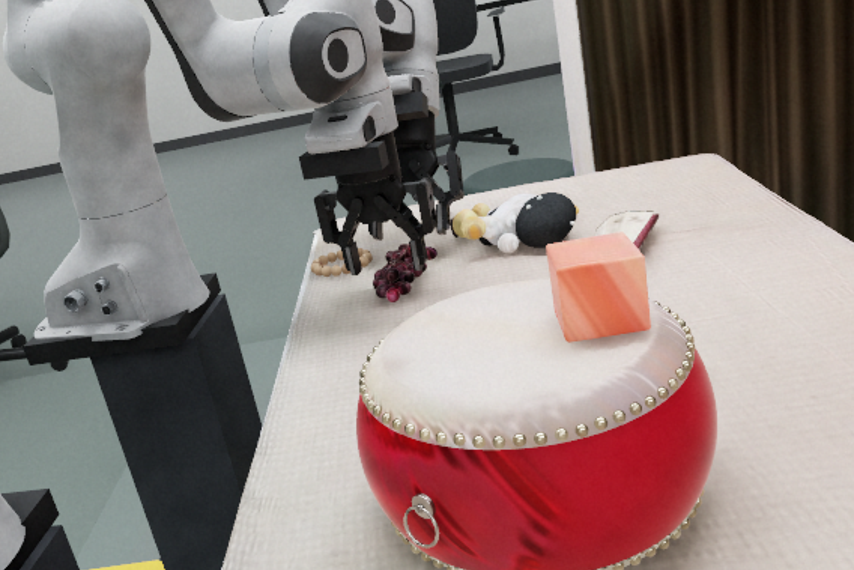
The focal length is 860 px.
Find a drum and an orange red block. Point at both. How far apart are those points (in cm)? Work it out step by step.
Drum: pixel (620, 453), depth ≈ 47.6 cm
Orange red block: pixel (593, 283), depth ≈ 52.1 cm
Gap in the image plane ≈ 9.4 cm
Depth gap = 52.1 - 47.6 = 4.5 cm
Distance = √(gap in the image plane² + depth gap²) = √(9.4² + 4.5²) = 10.4 cm
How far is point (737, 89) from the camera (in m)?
1.38
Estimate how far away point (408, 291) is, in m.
1.01
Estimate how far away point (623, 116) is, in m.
1.54
